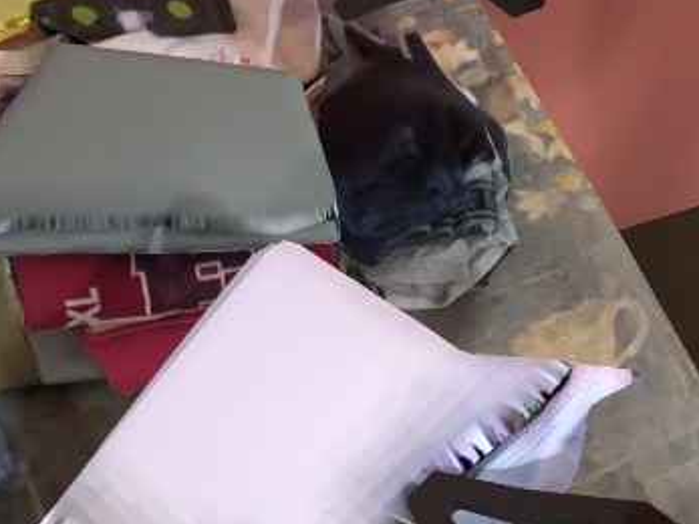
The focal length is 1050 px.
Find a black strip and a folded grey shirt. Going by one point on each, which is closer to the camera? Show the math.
Black strip: at (208, 9), depth ≈ 84.4 cm
Folded grey shirt: at (127, 164), depth ≈ 68.7 cm
Compare the depths: 68.7 < 84.4
Answer: folded grey shirt
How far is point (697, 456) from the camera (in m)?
0.76
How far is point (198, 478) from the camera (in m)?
0.35
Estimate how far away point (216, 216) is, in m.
0.68
